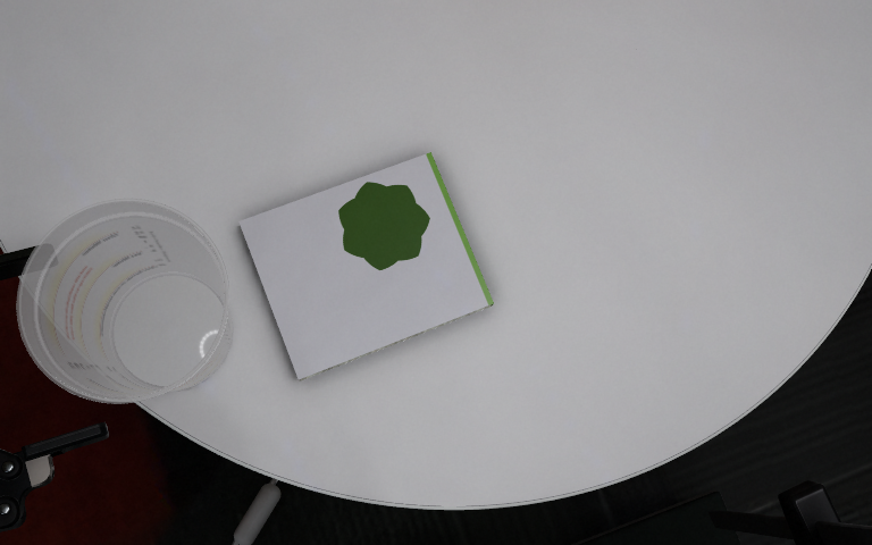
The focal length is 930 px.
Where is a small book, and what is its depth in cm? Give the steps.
Location: (365, 276)
Opposite edges: (269, 301), (463, 228)
Span in the image = √((463 − 269)² + (301 − 228)²) = 207 px
Real span ≈ 11.8 cm
Depth = focal length × real span ÷ span in the image = 930 × 11.8 ÷ 207 = 53.0 cm
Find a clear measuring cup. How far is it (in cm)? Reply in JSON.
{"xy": [84, 295], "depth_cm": 47.4}
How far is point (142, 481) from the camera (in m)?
1.21
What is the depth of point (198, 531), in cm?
120.2
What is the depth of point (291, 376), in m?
0.52
